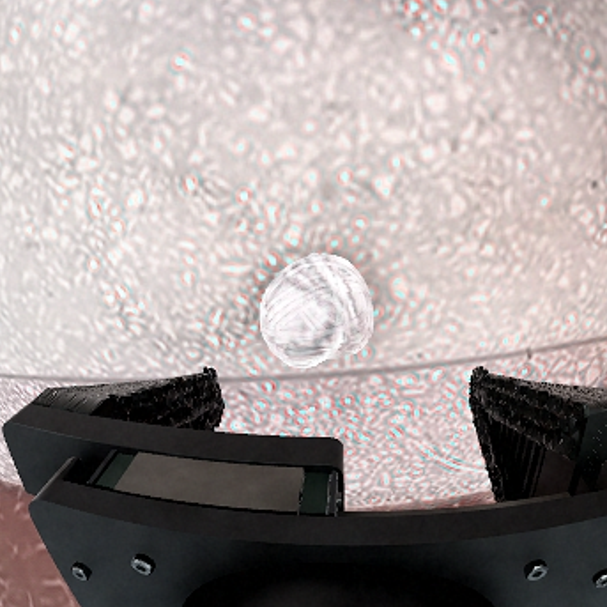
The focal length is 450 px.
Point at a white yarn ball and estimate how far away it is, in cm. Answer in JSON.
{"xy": [330, 324], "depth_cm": 25.4}
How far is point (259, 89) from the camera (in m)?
0.268
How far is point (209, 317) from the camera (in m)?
0.330
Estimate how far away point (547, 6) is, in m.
0.250
